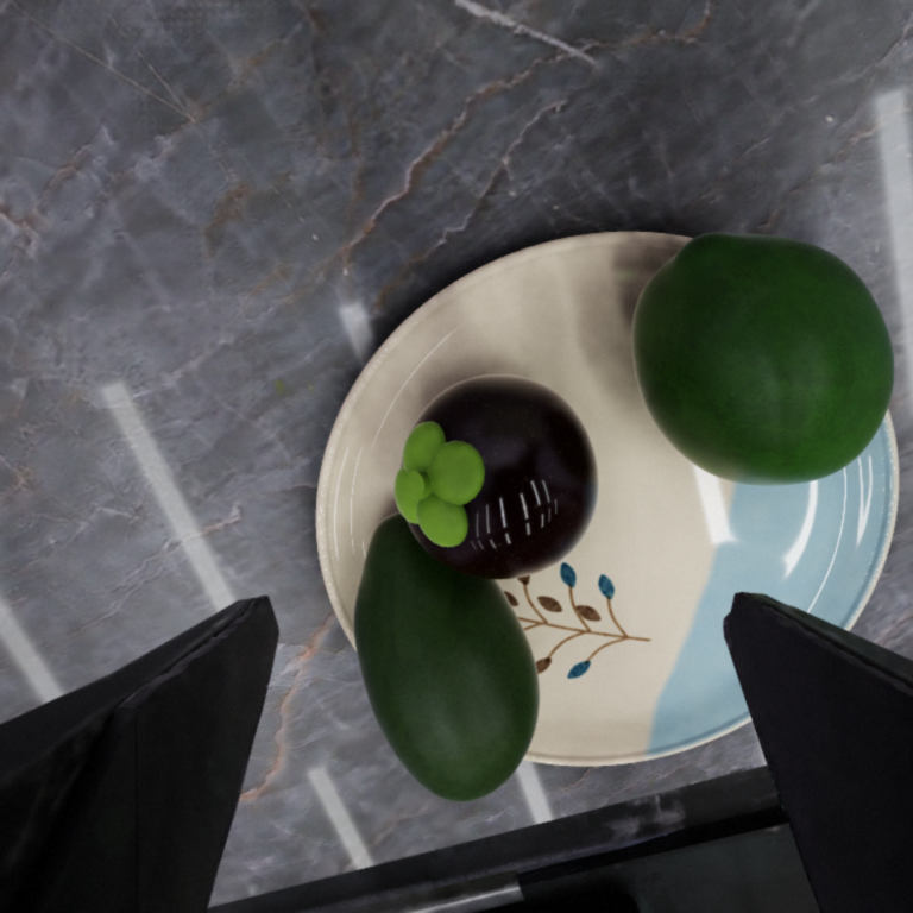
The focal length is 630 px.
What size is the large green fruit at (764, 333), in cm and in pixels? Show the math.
Physical size ≈ 6.8 cm
Endpoints: (755, 484), (770, 235)
Size in pixels = sqrt((770 - 755)^2 + (484 - 235)^2) = 249 px
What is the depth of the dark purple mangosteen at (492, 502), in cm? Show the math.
Physical size ≈ 6.0 cm
Endpoints: (472, 576), (527, 378)
Size in pixels = sqrt((527 - 472)^2 + (576 - 378)^2) = 205 px
Depth = focal length * physical size / size in pixels = 630 * 6.0 / 205 = 18.4 cm
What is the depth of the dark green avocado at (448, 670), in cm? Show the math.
Physical size ≈ 9.2 cm
Endpoints: (376, 527), (504, 782)
Size in pixels = sqrt((504 - 376)^2 + (782 - 527)^2) = 285 px
Depth = focal length * physical size / size in pixels = 630 * 9.2 / 285 = 20.3 cm
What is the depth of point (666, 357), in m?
0.172
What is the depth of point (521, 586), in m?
0.246
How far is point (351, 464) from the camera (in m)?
0.224
